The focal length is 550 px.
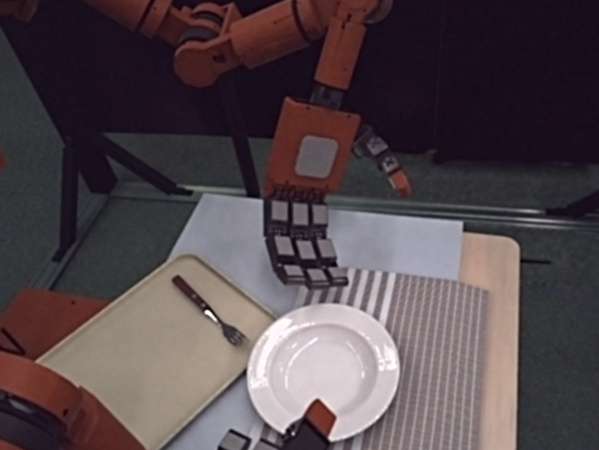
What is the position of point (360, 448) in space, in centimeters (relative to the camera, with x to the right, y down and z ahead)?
(8.0, 29.3, 71.3)

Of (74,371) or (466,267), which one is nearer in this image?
(74,371)

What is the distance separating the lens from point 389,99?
6.458 feet

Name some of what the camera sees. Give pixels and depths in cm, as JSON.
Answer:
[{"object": "white rimmed bowl", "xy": [366, 382], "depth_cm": 76.2}, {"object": "fork", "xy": [180, 281], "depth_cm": 93.2}]

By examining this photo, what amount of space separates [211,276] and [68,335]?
57.7cm

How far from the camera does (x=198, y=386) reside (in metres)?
0.80

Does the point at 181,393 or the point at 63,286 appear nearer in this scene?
the point at 181,393

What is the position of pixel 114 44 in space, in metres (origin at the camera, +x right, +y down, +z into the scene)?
(-0.700, -0.681, 2.117)

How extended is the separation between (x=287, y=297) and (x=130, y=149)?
166.4 centimetres

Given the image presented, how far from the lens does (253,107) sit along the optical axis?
218.3 cm

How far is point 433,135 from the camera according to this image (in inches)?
79.59

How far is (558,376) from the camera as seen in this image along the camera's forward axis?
1.42 metres

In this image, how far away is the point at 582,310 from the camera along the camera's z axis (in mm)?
1550

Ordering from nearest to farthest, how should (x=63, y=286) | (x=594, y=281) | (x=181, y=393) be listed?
(x=181, y=393) → (x=594, y=281) → (x=63, y=286)

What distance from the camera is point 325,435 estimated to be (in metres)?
0.48

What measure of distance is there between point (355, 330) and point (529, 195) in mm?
1321

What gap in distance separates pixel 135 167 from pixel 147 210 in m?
0.17

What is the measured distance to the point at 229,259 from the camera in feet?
3.20
